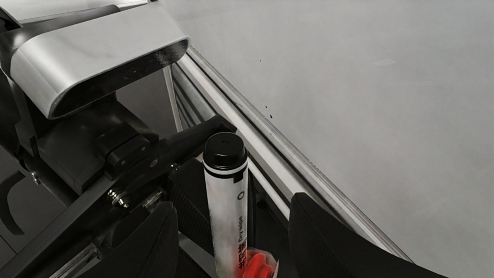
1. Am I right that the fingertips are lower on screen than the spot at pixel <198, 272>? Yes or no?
No.
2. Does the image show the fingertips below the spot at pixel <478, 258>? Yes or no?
No.
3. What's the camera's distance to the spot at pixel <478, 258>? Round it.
15 cm.
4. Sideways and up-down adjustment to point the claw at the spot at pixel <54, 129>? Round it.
9 cm left and 2 cm up.
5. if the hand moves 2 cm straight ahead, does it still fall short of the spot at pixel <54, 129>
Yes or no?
Yes.
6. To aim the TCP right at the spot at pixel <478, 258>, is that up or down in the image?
Down.
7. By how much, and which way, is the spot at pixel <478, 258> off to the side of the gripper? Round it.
12 cm right.
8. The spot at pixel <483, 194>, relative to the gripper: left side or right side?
Right.
